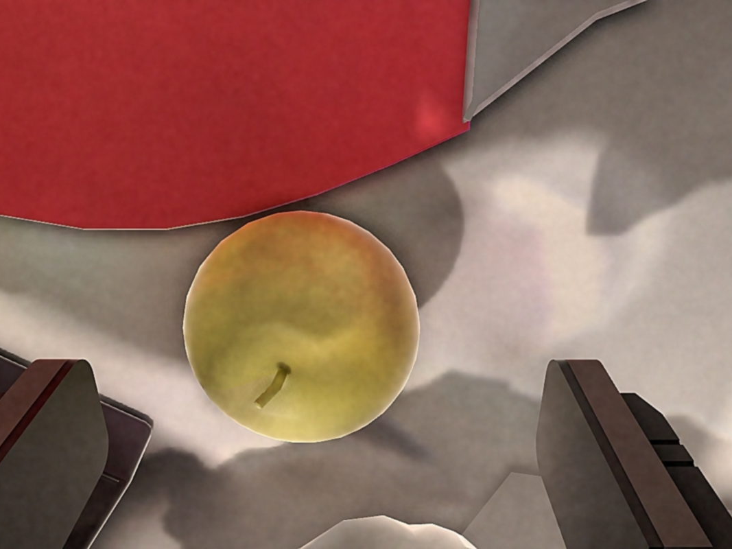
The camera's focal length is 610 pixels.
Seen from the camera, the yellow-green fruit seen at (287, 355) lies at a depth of 11.0 cm.
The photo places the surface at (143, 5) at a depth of 11.6 cm.
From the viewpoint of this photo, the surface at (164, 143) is 12.7 cm away.
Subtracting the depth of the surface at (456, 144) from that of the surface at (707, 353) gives 2.5 cm.
